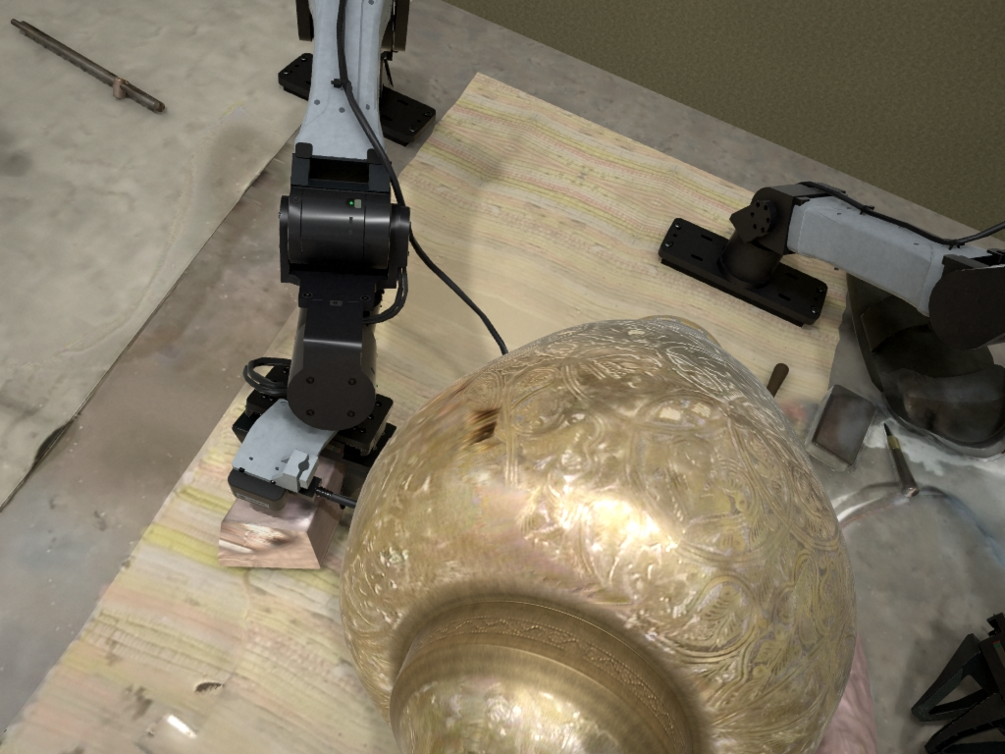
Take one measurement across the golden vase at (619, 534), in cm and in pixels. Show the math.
Actual size ≈ 27.2 cm
Opposite edges: (348, 534), (843, 534)
Size in pixels = 843 − 348 = 495 px
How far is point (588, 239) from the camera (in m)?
0.974
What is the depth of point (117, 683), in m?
0.605
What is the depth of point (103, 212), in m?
0.872
